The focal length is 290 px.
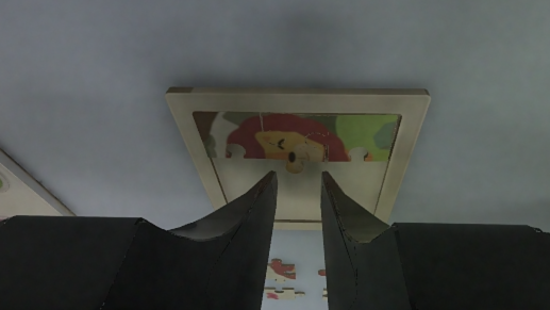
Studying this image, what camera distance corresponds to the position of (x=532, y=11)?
0.287ft

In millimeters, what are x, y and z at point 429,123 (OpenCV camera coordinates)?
(72, -15, 126)

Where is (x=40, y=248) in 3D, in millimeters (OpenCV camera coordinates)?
(-26, 11, 38)

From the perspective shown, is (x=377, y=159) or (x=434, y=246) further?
(x=377, y=159)

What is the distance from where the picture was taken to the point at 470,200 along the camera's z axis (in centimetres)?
16.4

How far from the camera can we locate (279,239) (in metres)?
0.220

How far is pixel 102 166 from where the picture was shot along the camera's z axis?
0.177 metres

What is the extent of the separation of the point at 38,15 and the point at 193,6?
5.6 centimetres

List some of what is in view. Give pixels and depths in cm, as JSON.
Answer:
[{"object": "wooden lion puzzle tray", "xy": [222, 180], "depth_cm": 17.0}, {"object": "lion mane puzzle tile", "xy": [233, 131], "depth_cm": 13.8}, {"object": "lion face puzzle tile", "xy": [296, 142], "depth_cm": 13.8}]

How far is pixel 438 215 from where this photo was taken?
0.585ft

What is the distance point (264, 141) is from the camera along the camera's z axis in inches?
5.50

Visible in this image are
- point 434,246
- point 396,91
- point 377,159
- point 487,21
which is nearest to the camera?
point 434,246

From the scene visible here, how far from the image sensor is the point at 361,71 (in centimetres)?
11.3

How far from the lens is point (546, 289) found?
0.089 feet

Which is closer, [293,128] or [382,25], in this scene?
[382,25]

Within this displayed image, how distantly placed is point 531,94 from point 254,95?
115 mm

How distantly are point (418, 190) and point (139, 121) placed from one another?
152 millimetres

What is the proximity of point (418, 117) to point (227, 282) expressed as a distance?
98 millimetres
